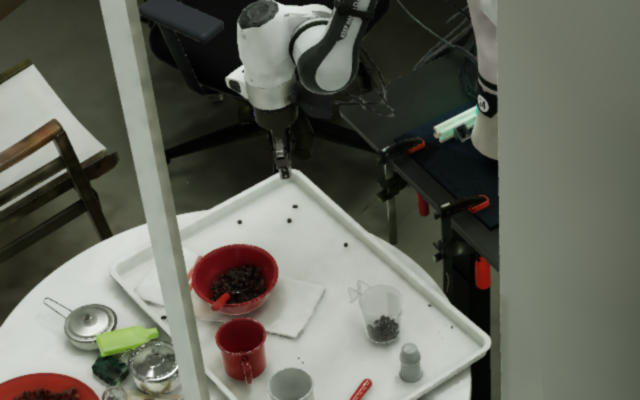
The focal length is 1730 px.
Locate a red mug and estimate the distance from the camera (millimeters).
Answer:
[242, 352], 3194 millimeters

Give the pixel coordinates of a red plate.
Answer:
[49, 380]

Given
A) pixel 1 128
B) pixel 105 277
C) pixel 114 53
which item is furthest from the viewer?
pixel 1 128

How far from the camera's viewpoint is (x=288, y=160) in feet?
9.94

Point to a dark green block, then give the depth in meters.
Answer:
(107,368), 3.178 meters

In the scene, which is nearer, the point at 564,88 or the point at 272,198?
the point at 564,88

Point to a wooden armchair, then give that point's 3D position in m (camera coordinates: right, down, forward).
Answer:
(58,157), at (-0.599, -0.097, 3.966)

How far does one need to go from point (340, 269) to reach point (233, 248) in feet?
0.69

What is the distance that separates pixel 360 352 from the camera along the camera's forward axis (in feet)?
10.41

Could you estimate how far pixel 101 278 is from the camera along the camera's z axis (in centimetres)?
337.7

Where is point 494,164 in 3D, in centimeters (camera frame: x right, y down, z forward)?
(32.8, -6.7, 325.9)

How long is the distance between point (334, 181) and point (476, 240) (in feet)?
4.94

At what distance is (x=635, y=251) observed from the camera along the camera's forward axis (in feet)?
5.08

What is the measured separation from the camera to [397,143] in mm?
3274

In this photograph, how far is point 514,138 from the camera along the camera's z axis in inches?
60.99

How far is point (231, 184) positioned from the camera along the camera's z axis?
4634 mm

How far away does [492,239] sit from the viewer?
3.13 metres

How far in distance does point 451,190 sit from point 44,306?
81.4cm

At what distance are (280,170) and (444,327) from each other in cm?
43.1

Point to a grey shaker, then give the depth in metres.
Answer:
(411, 369), 3.088 metres

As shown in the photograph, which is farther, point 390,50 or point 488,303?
point 390,50

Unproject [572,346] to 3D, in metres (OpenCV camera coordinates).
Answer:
(0.245, 0.142, 1.682)
